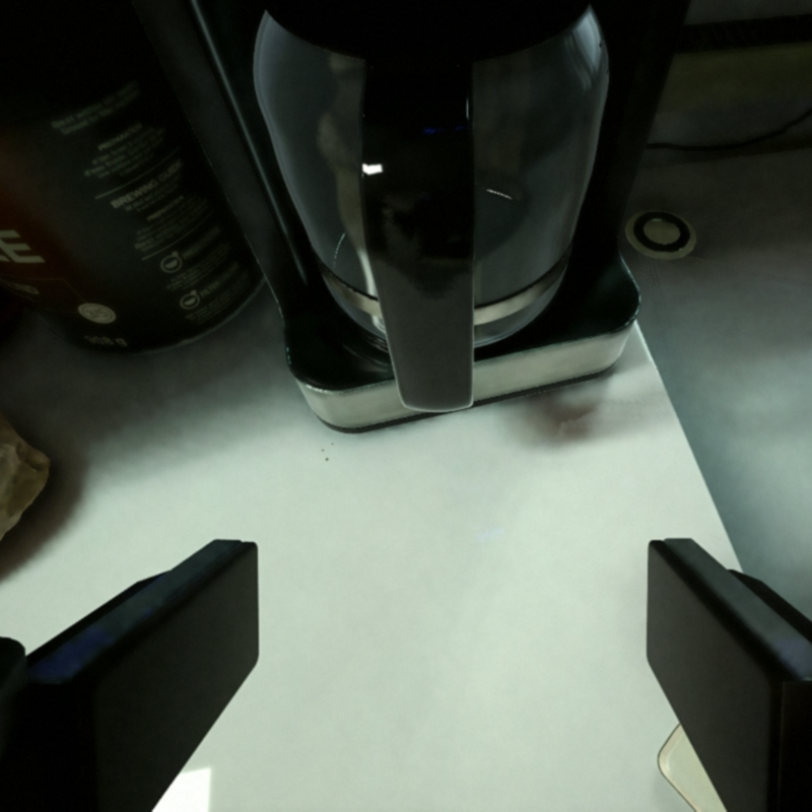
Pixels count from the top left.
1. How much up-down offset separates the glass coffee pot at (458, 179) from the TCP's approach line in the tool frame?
Up: 0.087 m
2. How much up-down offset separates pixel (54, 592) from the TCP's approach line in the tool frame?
Down: 0.073 m
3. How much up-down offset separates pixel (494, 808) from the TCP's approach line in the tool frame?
Down: 0.150 m
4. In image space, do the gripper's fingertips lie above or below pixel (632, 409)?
Below
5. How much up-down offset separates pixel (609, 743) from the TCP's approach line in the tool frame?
Down: 0.131 m
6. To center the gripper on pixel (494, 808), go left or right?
Right
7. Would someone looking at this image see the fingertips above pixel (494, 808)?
Yes
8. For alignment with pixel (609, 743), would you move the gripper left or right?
Right
